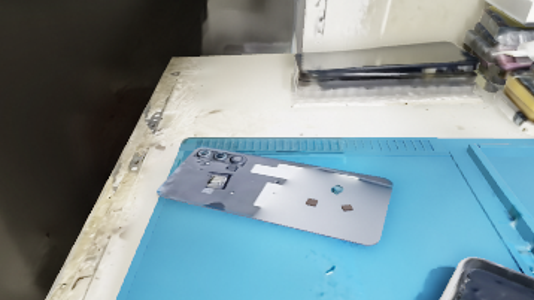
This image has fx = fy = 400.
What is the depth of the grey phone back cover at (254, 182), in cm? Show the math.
True size: about 15.0 cm
Endpoints: (179, 165), (386, 214)
Apparent size = sqrt((386 - 179)^2 + (214 - 165)^2) = 213 px
Distance = focal length * true size / apparent size = 400 * 15.0 / 213 = 28.2 cm
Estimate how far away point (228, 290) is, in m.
0.21
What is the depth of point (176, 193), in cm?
28.2
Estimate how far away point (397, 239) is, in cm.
23.5
